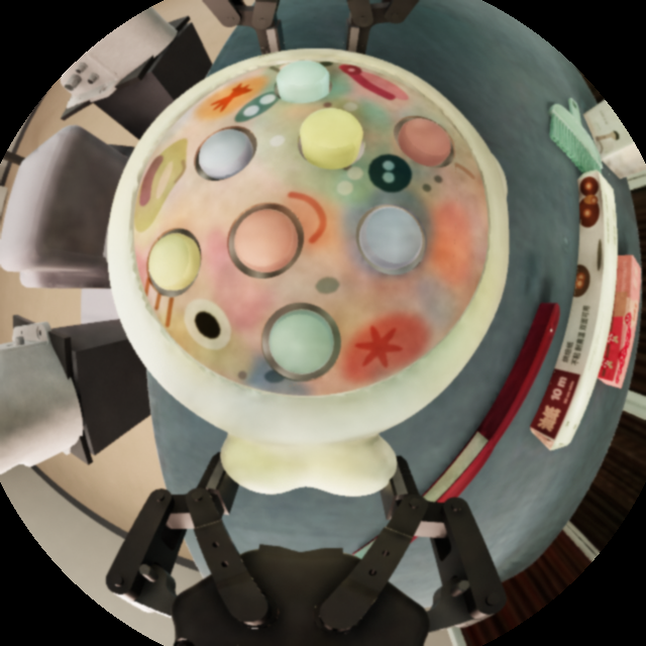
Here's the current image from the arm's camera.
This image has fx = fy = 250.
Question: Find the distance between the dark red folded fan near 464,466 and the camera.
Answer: Maybe 16.5 centimeters.

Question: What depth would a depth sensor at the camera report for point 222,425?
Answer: It's 8.9 centimeters away.

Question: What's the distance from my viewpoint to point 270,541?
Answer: Around 19.3 centimeters.

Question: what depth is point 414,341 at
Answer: That's 7.9 centimeters.

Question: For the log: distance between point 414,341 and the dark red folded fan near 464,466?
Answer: That's roughly 17.4 centimeters.

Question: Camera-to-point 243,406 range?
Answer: Close to 8.1 centimeters.

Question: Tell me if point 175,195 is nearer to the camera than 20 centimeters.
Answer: Yes

